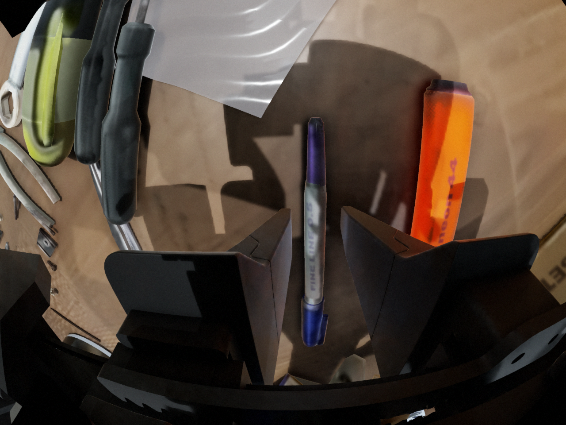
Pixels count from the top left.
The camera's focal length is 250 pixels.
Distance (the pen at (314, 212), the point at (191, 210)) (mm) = 60
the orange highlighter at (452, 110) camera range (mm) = 81
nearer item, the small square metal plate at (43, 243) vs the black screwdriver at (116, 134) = black screwdriver
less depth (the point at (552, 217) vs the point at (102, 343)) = point at (552, 217)
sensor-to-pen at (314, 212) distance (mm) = 109
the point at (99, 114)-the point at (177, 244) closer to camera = point at (99, 114)
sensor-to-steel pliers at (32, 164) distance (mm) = 102
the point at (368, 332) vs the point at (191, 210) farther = point at (368, 332)
